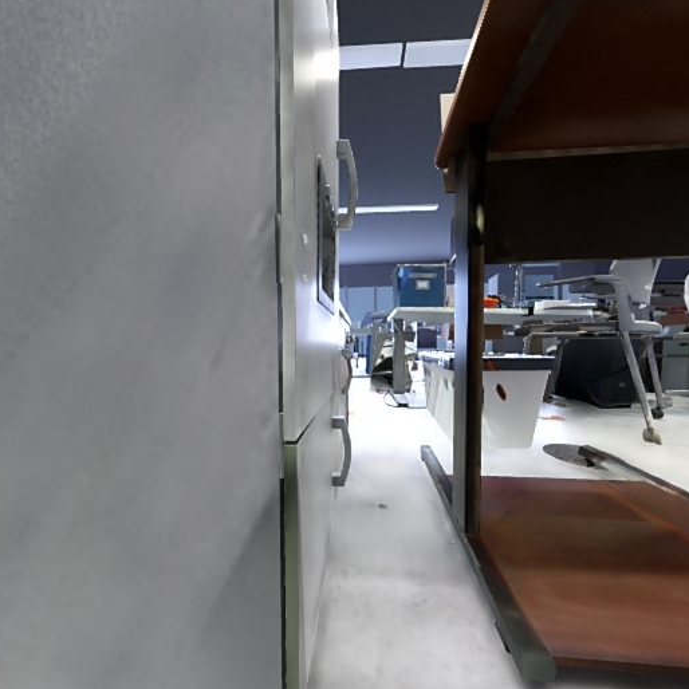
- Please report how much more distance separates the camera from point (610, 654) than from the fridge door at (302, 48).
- 4.4 cm
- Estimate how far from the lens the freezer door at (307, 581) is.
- 20.9 cm
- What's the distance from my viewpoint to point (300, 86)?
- 20.0 cm
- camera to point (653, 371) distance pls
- 127.1 cm
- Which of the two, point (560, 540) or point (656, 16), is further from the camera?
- Point (560, 540)
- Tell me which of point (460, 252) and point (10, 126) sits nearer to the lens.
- Point (10, 126)
